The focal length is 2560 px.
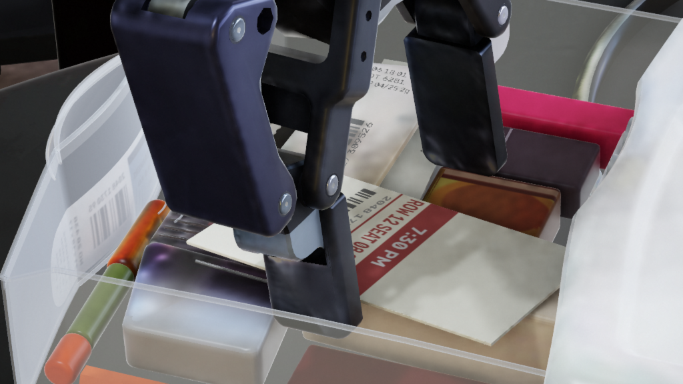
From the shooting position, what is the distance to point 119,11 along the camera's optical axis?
531mm

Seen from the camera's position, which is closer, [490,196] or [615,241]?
[615,241]

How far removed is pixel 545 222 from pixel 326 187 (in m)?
0.106

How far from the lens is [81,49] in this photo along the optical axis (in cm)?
120.7

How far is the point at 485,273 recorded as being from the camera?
618mm

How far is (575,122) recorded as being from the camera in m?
0.690

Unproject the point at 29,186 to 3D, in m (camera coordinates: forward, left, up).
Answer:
(0.886, 0.108, 0.002)

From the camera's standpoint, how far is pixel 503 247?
63.1 centimetres

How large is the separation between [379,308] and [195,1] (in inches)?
4.26

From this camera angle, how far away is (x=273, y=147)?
547mm

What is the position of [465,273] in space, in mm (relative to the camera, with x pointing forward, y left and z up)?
(618, -30, -20)

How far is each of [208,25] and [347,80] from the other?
0.050 metres

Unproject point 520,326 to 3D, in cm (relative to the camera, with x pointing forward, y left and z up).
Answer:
(61.0, -4.3, -3.2)

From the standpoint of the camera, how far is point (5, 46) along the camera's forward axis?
2.190 m

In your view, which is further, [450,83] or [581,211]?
[450,83]

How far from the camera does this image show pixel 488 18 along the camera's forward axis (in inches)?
24.26

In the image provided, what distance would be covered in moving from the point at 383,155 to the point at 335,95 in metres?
0.114

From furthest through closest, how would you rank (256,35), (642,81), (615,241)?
(642,81) > (615,241) > (256,35)

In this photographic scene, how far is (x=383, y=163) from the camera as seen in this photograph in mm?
671

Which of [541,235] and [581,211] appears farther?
[541,235]

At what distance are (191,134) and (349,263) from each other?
0.210 ft

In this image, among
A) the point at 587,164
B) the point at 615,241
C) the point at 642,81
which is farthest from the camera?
the point at 587,164

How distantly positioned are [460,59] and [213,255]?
0.083 m
